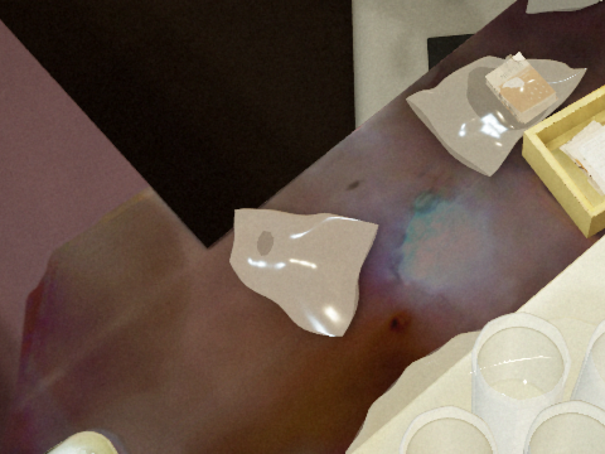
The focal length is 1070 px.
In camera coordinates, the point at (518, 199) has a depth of 117.8 cm.
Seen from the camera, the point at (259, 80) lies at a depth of 222.1 cm.
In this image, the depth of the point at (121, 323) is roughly 118.8 cm.
